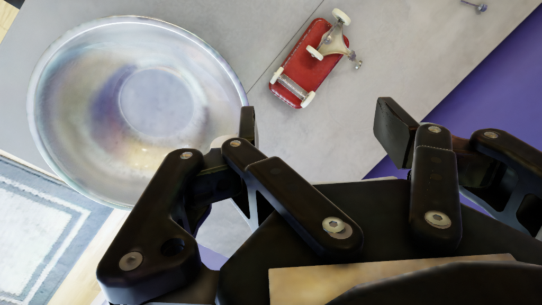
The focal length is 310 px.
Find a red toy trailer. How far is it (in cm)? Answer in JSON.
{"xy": [306, 54], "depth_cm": 34.4}
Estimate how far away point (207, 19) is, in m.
0.330
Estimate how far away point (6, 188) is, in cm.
112.5
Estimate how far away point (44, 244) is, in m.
1.259
